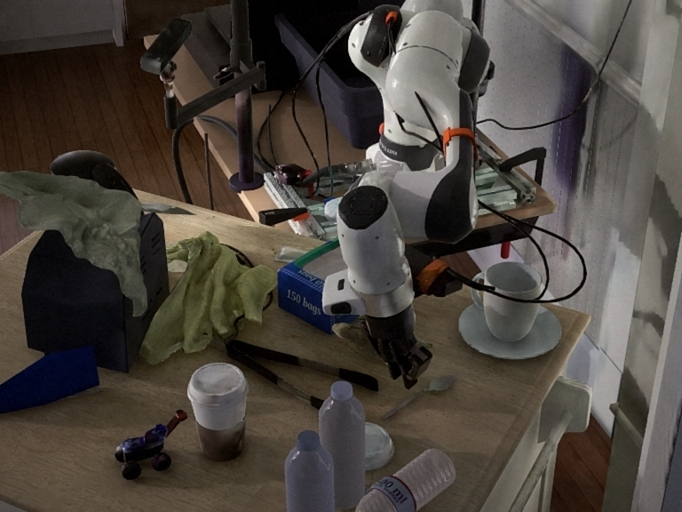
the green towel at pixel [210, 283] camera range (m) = 2.00
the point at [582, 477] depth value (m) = 2.98
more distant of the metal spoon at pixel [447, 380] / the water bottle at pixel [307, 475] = metal spoon
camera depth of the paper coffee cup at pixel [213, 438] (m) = 1.69
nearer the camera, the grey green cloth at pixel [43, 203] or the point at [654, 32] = grey green cloth at pixel [43, 203]
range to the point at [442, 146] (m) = 1.71
